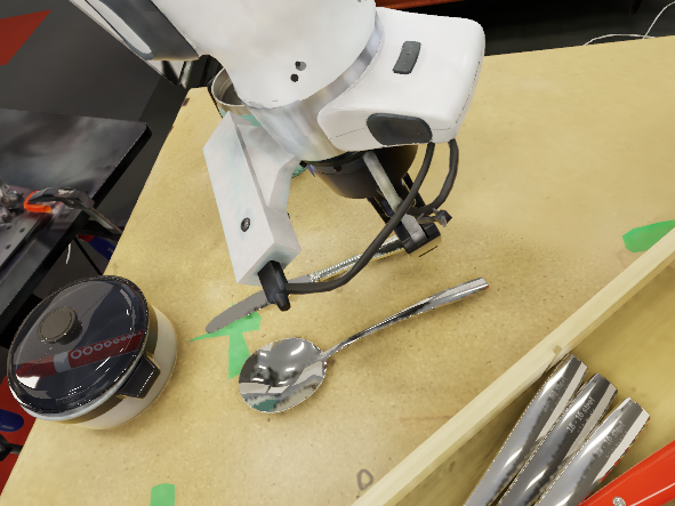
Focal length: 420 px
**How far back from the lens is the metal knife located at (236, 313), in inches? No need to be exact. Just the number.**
16

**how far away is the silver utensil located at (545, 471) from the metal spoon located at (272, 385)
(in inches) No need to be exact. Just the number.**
9

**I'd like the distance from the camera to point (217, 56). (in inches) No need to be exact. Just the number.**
8

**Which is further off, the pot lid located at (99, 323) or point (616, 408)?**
pot lid located at (99, 323)

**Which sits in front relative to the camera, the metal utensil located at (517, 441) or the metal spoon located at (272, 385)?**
metal utensil

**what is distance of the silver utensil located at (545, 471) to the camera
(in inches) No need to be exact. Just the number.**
7

